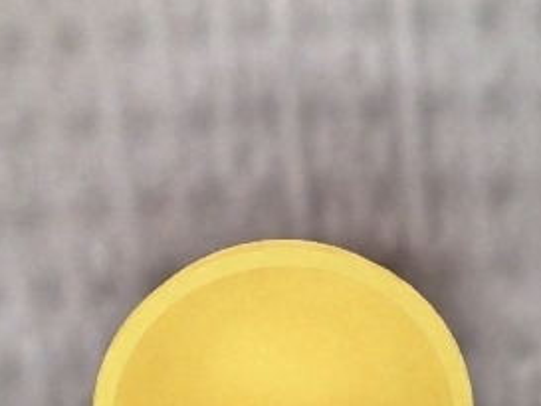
Find the depth of the yellow bowl located at <236, 387>. I need it in cm. Reply in plain English. The picture puts the yellow bowl located at <236, 387> at a depth of 17.2cm.
Report the depth value at the point at <167, 333>. I need it in cm. Reply in plain English. The camera's distance to the point at <167, 333> comes out to 16.6cm.
How far does the camera sit from the point at <161, 319> in cm? Reply in plain English. Along the camera's viewing axis, the point at <161, 319> is 16.2cm out.
